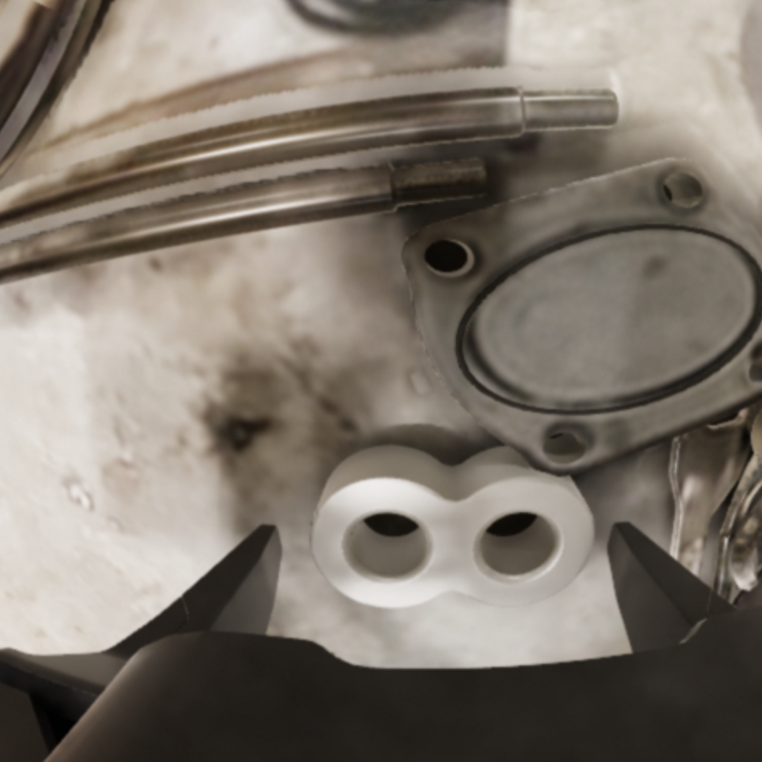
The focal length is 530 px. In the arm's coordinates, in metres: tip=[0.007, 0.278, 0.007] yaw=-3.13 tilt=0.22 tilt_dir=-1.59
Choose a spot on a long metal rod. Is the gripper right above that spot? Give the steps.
Long metal rod: pixel (16, 266)
Going straight down, the gripper lands at: (443, 506)
Offset right in the image ≈ -0.127 m
Offset up in the image ≈ 0.072 m
Image right, in the arm's axes = (cos(yaw), sin(yaw)) = (cos(-3.13), sin(-3.13)) = (-1.000, -0.012)
Image up, in the arm's axes = (-sin(yaw), cos(yaw)) = (0.012, -1.000)
Move = offset right × image right + offset up × image up = -0.127 × (-1.000, -0.012) + 0.072 × (0.012, -1.000) = (0.128, -0.070) m
Target = tip + move = (0.007, 0.278) + (0.128, -0.070) = (0.135, 0.208) m
Distance to move = √(0.128² + (-0.070)²) = 0.146 m
Lined up (within 0.02 m)? 0.146 ≥ 0.02, so no
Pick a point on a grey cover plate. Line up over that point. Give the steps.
Grey cover plate: pixel (553, 342)
Going straight down, the gripper lands at: (443, 506)
Offset right in the image ≈ 0.025 m
Offset up in the image ≈ 0.052 m
Image right, in the arm's axes = (cos(yaw), sin(yaw)) = (cos(-3.13), sin(-3.13)) = (-1.000, -0.012)
Image up, in the arm's axes = (-sin(yaw), cos(yaw)) = (0.012, -1.000)
Move = offset right × image right + offset up × image up = 0.025 × (-1.000, -0.012) + 0.052 × (0.012, -1.000) = (-0.024, -0.052) m
Target = tip + move = (0.007, 0.278) + (-0.024, -0.052) = (-0.017, 0.226) m
Distance to move = √((-0.024)² + (-0.052)²) = 0.057 m
Already lined up (within 0.02 m)? 0.057 ≥ 0.02, so no
